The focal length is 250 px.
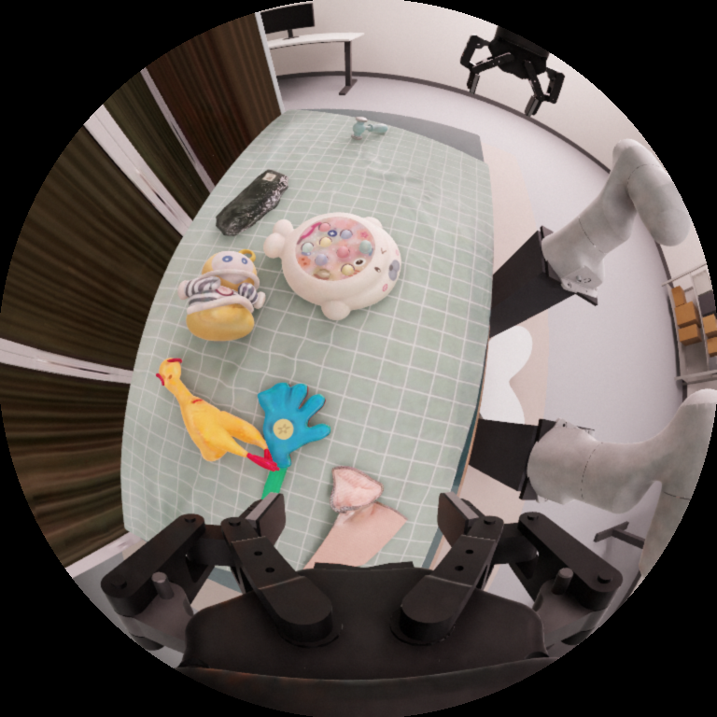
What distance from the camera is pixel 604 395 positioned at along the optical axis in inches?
43.34

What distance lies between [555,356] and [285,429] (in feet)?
4.869

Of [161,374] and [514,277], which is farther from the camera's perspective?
[514,277]

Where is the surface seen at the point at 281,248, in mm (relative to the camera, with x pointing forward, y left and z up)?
(418, 143, 204)

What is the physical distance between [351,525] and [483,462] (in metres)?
0.399

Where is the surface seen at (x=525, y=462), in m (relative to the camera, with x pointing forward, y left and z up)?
(0.394, -0.337, -0.210)

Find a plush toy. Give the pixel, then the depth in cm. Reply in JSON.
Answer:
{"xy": [231, 309], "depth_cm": 35.3}

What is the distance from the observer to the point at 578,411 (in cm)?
108.7

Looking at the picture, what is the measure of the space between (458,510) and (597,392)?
6.114 ft

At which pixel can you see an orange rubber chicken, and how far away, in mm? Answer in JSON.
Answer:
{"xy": [214, 445], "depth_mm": 340}

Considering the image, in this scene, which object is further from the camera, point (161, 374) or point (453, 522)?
point (161, 374)

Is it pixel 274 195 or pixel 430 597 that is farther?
pixel 274 195

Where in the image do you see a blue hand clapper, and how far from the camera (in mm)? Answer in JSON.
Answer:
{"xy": [292, 418], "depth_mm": 385}

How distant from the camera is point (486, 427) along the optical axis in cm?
59.8

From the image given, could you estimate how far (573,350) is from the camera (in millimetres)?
1148

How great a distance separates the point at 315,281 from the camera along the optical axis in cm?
39.3

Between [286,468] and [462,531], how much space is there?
13.93 inches

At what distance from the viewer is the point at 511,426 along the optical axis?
1.598 feet

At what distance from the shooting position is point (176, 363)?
38.3 cm

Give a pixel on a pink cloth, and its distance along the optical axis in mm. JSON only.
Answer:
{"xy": [356, 526], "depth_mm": 346}

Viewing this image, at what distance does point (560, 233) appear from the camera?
15.64 inches
